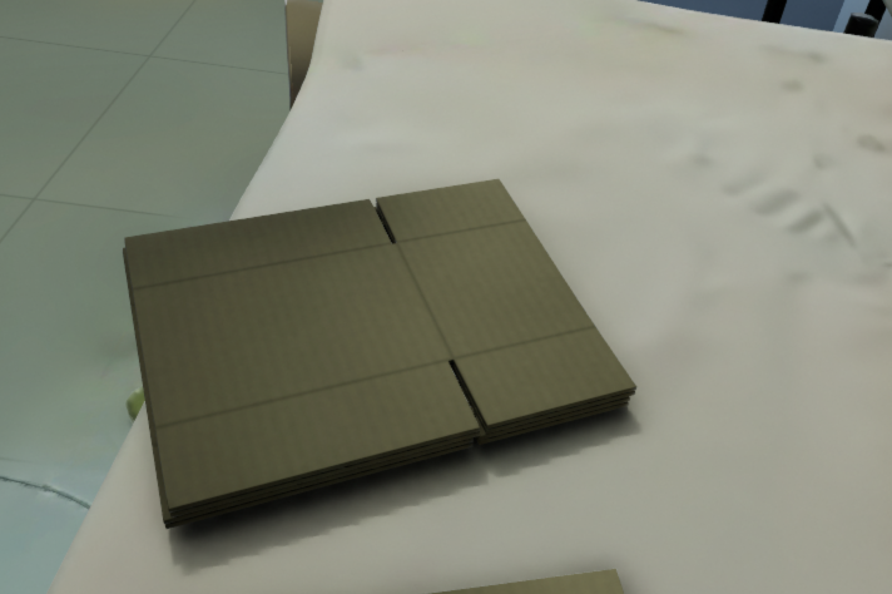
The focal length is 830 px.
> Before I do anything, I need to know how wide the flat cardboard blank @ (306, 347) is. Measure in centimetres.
20.8
